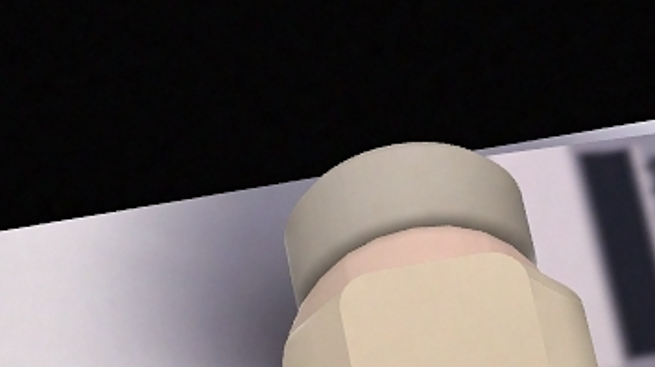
**From the viewpoint of this shot, is the spot at (310, 82) under 2 meters away? Format: JSON**
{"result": false}

**From the viewpoint of this shot, is the spot at (266, 135) under 5 meters away? Format: JSON**
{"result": true}

**From the viewpoint of this shot, is the spot at (528, 168) under 0.7 meters away? Format: JSON**
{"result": false}

**From the viewpoint of this shot, is the spot at (275, 137) under 1 meter away? Format: JSON**
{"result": false}

**From the viewpoint of this shot, is the spot at (213, 275) under 3.2 meters away? Format: JSON**
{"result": true}

**From the viewpoint of this shot, is the spot at (47, 266) under 1 meter away? Format: JSON**
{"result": false}

**How far away does the spot at (351, 200) sit from the point where this was shot, in meters? Format: JSON**
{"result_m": 1.35}

**From the spot at (47, 266), how far is the spot at (351, 200), in meters? Format: JSON**
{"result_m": 0.32}

